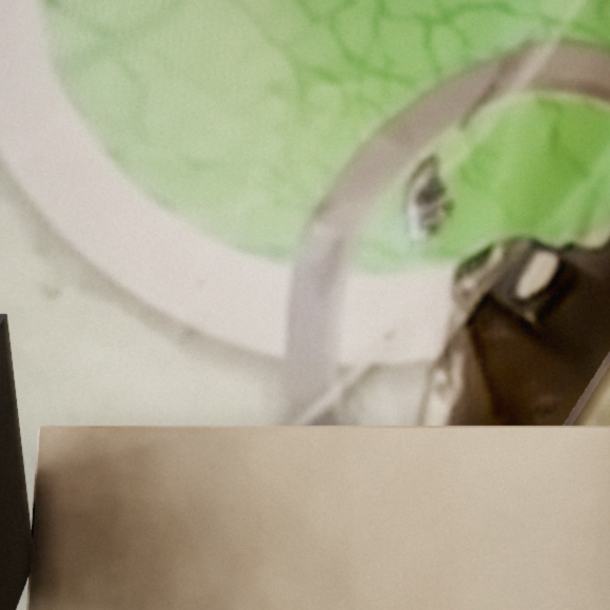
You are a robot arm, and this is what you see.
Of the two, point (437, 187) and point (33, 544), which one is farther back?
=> Point (437, 187)
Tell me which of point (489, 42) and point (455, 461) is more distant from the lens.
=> Point (489, 42)
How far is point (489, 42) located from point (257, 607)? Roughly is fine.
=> 0.10 m
